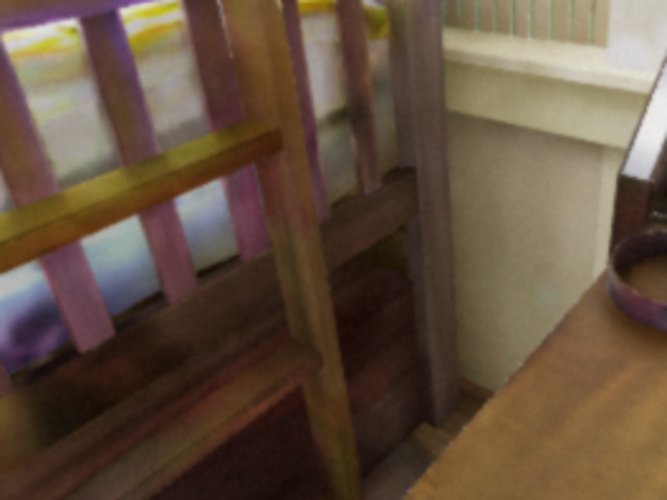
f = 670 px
What distance separates the purple-grey ring at pixel (648, 311) from the surface at (319, 392)?
Answer: 69.0 cm
What distance separates the surface at (632, 198) from the surface at (397, 433)?
Answer: 99.6 cm
What distance separates the surface at (622, 405) from the surface at (269, 349)?
Answer: 83.4 cm
What distance separates the surface at (395, 31) from the surface at (11, 387)?
Answer: 61.2 cm
What's the depth of the purple-grey ring at pixel (648, 311) in this frame?
Answer: 24.6 cm
